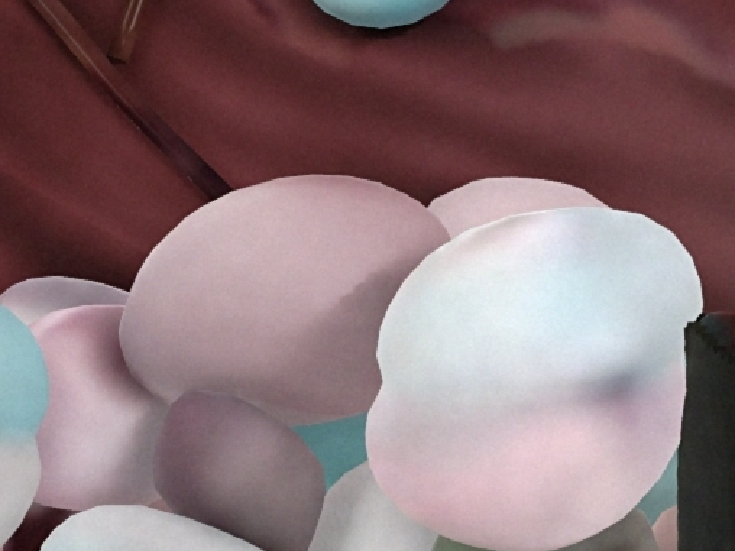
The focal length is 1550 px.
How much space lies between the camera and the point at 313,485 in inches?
5.78

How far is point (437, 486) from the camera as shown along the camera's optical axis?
0.117 metres

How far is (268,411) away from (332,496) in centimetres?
1.1

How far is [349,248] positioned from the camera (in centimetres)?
14.2

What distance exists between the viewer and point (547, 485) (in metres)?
0.114

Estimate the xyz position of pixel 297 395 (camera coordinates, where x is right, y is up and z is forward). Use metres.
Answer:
(-0.007, -0.012, 0.152)

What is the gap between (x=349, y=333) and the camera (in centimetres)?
14.4

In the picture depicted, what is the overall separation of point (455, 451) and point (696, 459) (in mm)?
46

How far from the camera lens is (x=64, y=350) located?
162 mm

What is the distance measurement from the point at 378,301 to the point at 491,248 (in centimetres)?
2.7

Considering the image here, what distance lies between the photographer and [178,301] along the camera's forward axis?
5.67 inches

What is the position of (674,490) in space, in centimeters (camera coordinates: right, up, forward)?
(3.1, -2.2, 15.9)

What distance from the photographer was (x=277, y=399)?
153 mm

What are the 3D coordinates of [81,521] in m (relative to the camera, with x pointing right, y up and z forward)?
(-0.026, -0.022, 0.142)

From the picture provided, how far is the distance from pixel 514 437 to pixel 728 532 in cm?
5.1

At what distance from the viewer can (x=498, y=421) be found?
11.5 centimetres
